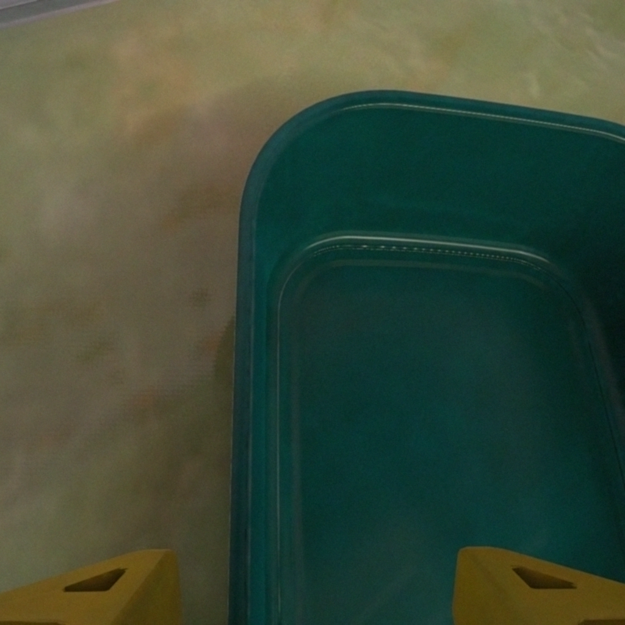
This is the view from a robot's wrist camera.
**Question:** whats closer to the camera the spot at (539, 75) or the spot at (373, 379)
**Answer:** The spot at (373, 379)

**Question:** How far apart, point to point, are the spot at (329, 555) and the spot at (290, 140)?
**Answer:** Approximately 12.5 centimeters

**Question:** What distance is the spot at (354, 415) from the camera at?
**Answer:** Approximately 18.7 centimeters

